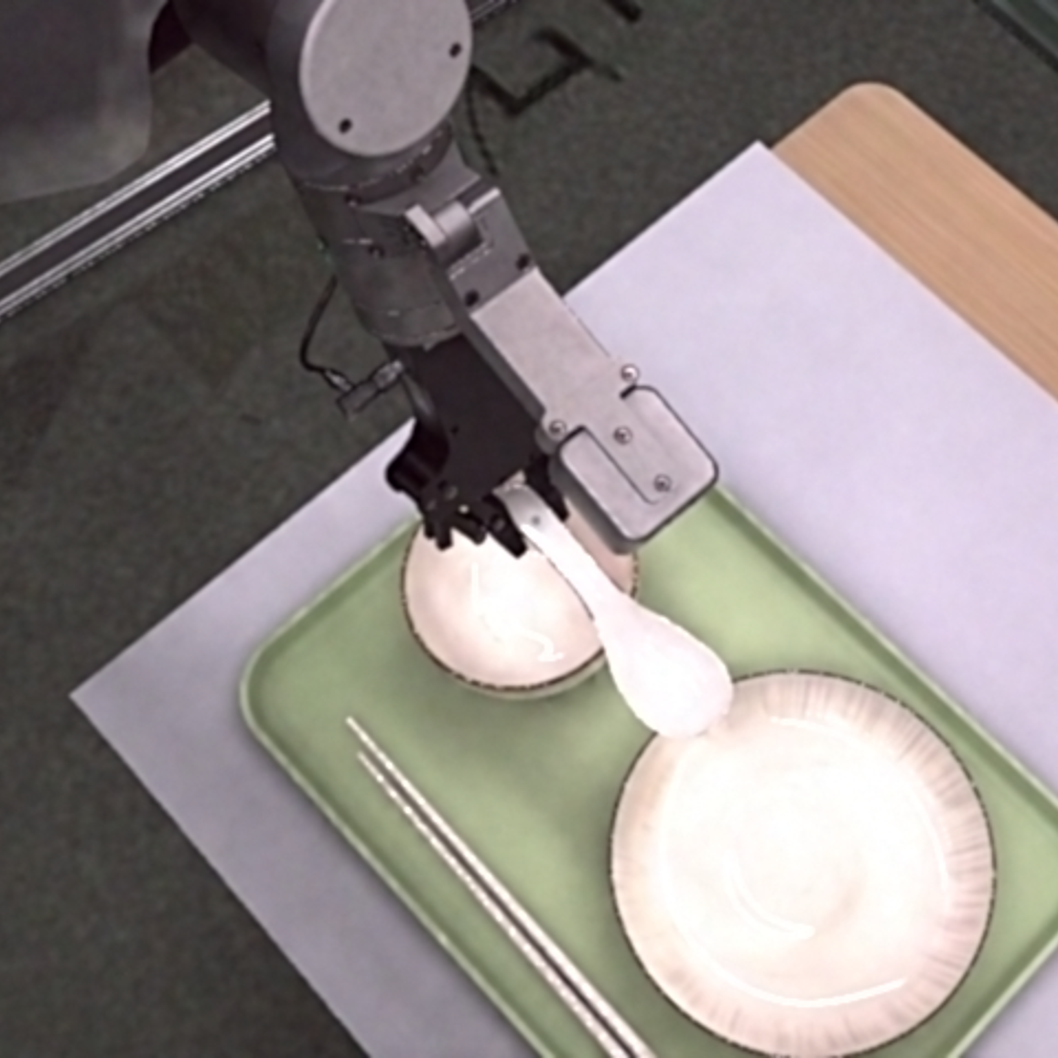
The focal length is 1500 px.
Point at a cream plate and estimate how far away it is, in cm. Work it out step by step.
Pixel: (770, 867)
Opposite edges: (608, 864), (995, 864)
Size in the image = 995 - 608 = 387 px
True size ≈ 18.1 cm
Depth = focal length · true size / size in the image = 1500 · 18.1 / 387 = 70.2 cm
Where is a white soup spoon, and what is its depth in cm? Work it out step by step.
Pixel: (640, 649)
Opposite edges: (518, 526), (716, 724)
Size in the image = √((716 - 518)² + (724 - 526)²) = 280 px
True size ≈ 12.0 cm
Depth = focal length · true size / size in the image = 1500 · 12.0 / 280 = 64.3 cm
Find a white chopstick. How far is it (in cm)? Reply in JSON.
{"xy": [430, 812], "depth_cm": 73.2}
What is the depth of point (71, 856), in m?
1.352
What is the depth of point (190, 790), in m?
0.741
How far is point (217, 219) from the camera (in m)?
1.621
